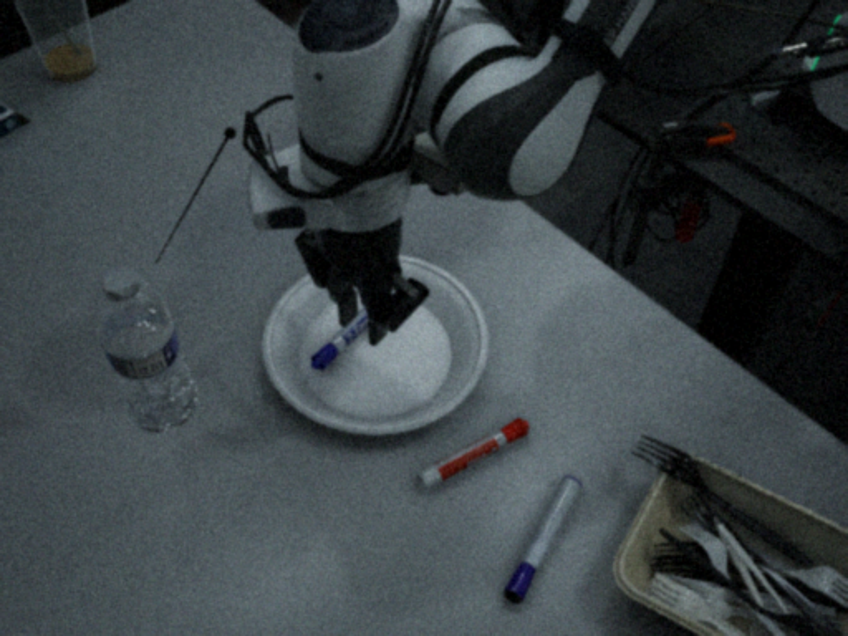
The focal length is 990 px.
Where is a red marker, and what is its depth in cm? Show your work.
Pixel: (487, 444)
Opposite edges: (419, 483), (505, 436)
Span in the image = √((505 - 419)² + (483 - 436)²) = 98 px
Real span ≈ 9.2 cm
Depth = focal length · real span / span in the image = 990 · 9.2 / 98 = 92.9 cm
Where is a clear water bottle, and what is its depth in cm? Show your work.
Pixel: (161, 393)
Opposite edges: (114, 370), (178, 346)
Span in the image = √((178 - 114)² + (370 - 346)²) = 68 px
Real span ≈ 5.8 cm
Depth = focal length · real span / span in the image = 990 · 5.8 / 68 = 84.4 cm
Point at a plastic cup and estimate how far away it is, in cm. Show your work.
Pixel: (48, 24)
Opposite edges: (33, 43), (90, 32)
Span in the image = √((90 - 33)² + (43 - 32)²) = 58 px
Real span ≈ 6.8 cm
Depth = focal length · real span / span in the image = 990 · 6.8 / 58 = 116.1 cm
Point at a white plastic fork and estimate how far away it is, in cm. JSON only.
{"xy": [722, 607], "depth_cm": 83.2}
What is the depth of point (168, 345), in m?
0.856
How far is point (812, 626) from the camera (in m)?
0.822
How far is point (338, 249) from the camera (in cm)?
82.0
